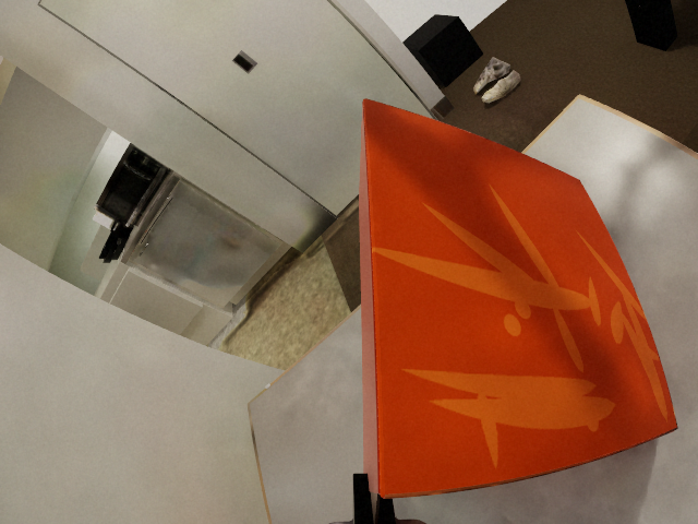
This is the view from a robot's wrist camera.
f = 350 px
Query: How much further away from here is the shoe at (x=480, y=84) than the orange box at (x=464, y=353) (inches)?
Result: 60.9 inches
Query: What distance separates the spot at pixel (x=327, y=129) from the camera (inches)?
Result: 67.7 inches
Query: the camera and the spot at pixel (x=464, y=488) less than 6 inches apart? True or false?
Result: true
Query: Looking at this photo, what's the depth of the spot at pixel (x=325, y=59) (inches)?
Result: 58.5 inches
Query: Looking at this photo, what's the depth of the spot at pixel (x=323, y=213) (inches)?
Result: 80.1 inches
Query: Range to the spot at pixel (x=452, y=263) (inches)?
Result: 5.7 inches
